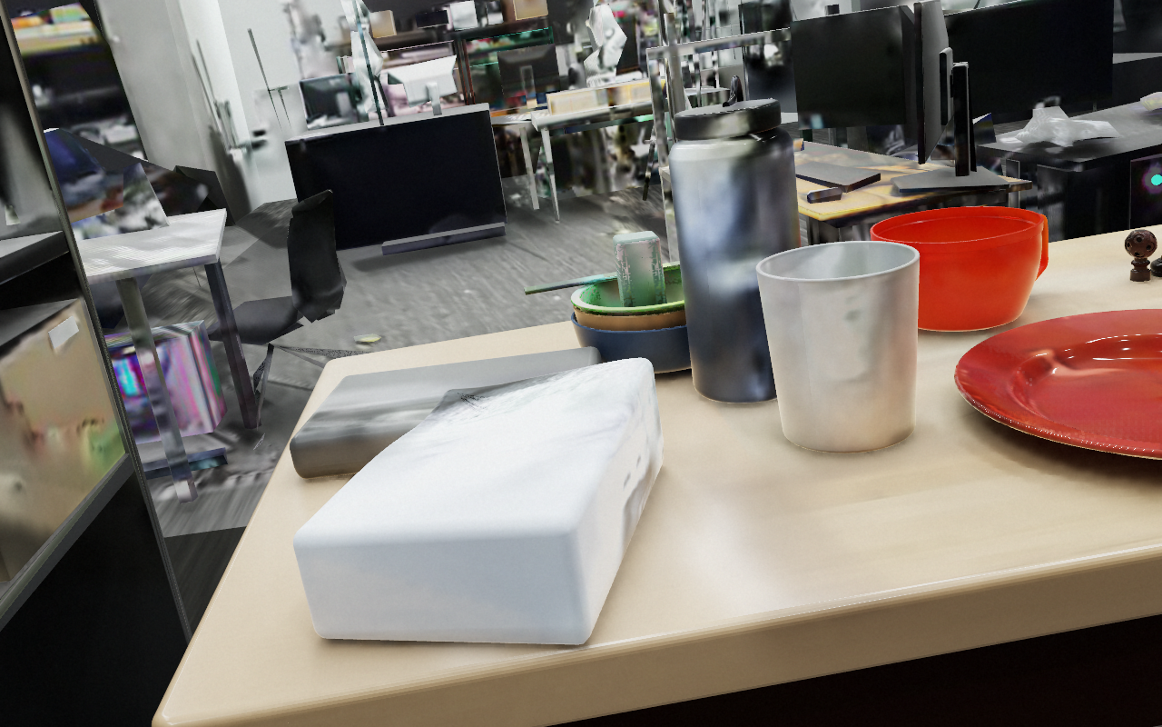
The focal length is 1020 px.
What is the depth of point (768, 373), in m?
0.741
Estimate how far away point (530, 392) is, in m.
0.641
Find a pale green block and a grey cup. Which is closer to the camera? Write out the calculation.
Pale green block: pixel (640, 264), depth ~ 82.9 cm
Grey cup: pixel (835, 344), depth ~ 61.9 cm
Comparison: 61.9 < 82.9
Answer: grey cup
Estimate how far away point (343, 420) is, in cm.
74.2
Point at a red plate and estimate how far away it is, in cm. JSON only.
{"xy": [1068, 394], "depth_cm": 67.8}
